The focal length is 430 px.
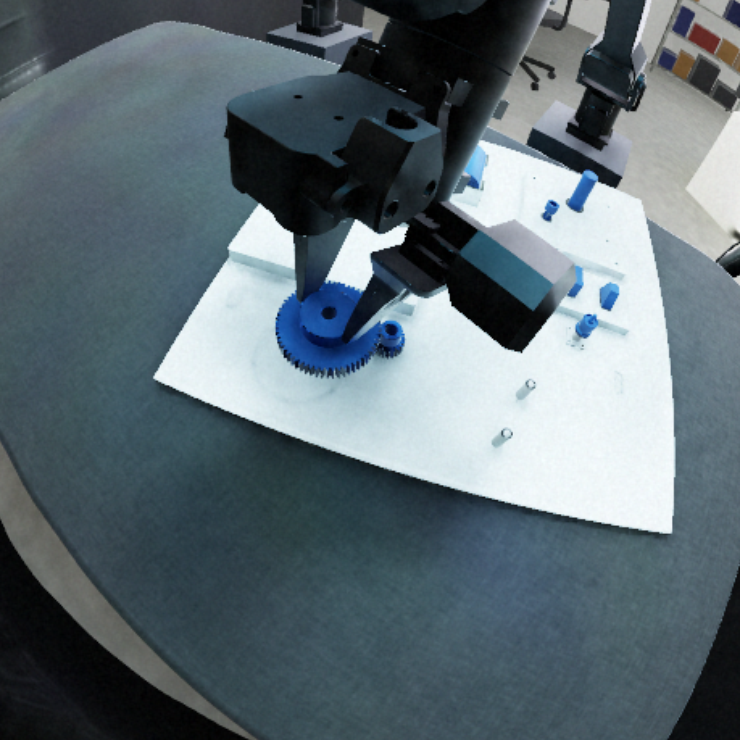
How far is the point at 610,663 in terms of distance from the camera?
0.21 metres

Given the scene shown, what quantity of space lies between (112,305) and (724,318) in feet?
1.96

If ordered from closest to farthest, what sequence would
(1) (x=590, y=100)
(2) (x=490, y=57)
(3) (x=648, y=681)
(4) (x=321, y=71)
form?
(2) (x=490, y=57)
(3) (x=648, y=681)
(1) (x=590, y=100)
(4) (x=321, y=71)

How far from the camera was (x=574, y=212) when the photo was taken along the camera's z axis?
1.222ft

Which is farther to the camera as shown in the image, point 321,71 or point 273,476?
point 321,71

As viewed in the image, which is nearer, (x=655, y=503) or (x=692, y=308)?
(x=655, y=503)

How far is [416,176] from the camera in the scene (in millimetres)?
107

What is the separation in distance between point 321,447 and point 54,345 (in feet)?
0.75

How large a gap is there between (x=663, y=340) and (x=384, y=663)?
0.34 meters

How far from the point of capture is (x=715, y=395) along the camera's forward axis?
30.6cm

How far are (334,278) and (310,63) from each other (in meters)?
0.44

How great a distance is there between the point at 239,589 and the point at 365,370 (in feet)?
0.53

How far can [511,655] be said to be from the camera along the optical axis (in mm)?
212

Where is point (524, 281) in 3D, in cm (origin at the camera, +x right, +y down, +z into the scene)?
(5.3, -2.9, 13.7)

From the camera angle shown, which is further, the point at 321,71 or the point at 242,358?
the point at 321,71

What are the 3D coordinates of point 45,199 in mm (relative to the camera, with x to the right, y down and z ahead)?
(-356, -173, 342)

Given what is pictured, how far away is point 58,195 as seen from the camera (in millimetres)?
345

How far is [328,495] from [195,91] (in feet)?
1.75

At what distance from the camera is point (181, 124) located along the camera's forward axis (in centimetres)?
41.1

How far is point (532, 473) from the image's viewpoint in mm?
261

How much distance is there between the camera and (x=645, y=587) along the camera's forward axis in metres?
0.23

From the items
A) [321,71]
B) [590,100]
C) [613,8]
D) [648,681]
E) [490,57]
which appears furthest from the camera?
[321,71]

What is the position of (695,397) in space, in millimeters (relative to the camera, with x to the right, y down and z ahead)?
(289, 35, 304)
